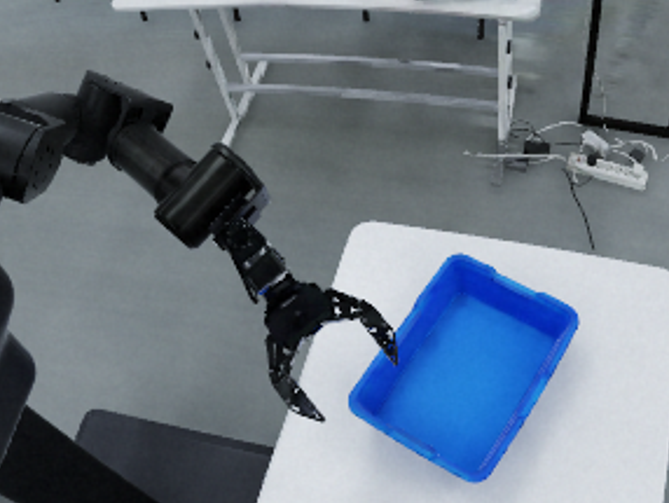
Tell me the distance between the camera and the blue bin at 485,396.
1: 1.09 meters 2: 2.00 meters
1
In this picture, how far from the camera is the surface at 113,426?
1: 0.87 meters 2: 1.72 meters
2
I'd like the distance from the camera to the surface at 370,183.
1: 1.09 meters 2: 2.37 meters 3: 0.50 meters
2
Depth of the surface at 305,445 from the viewer?
1: 5.11 meters 2: 0.50 meters 3: 2.36 meters 4: 1.09 meters
4
So how far away from us is the surface at 195,340 in this picture?
1: 2.14 meters 2: 1.30 meters
1
If I'm looking through this camera, how far away is the surface at 438,326?
1: 2.03 meters 2: 3.50 meters 3: 0.68 meters 4: 1.17 meters
4
depth from camera for the surface at 445,214
1: 2.25 meters 2: 3.79 meters
1
